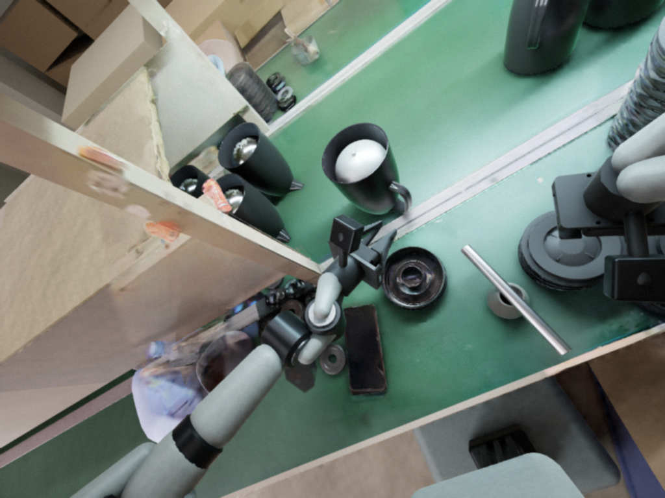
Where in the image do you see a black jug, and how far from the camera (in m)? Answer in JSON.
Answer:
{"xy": [372, 158], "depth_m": 0.495}

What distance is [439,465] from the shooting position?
85.4cm

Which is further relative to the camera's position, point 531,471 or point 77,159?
point 531,471

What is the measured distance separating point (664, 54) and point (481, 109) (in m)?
0.307

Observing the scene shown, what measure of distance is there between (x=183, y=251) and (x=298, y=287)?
11.21 inches

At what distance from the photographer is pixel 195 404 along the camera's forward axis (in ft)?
2.249

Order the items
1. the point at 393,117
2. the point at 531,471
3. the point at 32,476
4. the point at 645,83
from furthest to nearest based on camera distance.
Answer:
the point at 32,476
the point at 393,117
the point at 645,83
the point at 531,471

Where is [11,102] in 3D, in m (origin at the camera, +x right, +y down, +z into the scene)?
(-0.238, -0.108, 0.204)

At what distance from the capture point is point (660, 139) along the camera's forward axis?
0.224 metres

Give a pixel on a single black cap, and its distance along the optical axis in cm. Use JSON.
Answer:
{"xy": [414, 288], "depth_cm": 55.4}

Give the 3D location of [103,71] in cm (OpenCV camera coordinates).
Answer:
(-126.9, -98.8, 152.4)

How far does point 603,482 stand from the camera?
705 mm

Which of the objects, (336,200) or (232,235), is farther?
(336,200)

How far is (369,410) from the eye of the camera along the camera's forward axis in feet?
1.730

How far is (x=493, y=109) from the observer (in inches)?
24.02

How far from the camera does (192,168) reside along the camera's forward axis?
2.393 feet

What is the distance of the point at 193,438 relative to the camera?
1.046 ft

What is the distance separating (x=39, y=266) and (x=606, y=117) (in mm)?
1132

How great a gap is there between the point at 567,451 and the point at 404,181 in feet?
2.806
